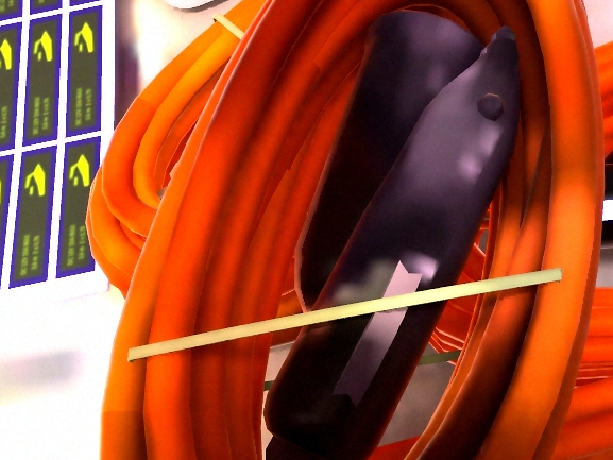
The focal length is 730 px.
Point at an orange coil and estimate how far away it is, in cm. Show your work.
Pixel: (405, 214)
Edges: (125, 300), (592, 300)
Size in the image = 592 − 125 = 467 px
Real size ≈ 7.6 cm
Depth = focal length × real size / size in the image = 730 × 7.6 / 467 = 11.9 cm
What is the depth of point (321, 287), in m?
0.13
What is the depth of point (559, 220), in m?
0.12
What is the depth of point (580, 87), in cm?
12.2
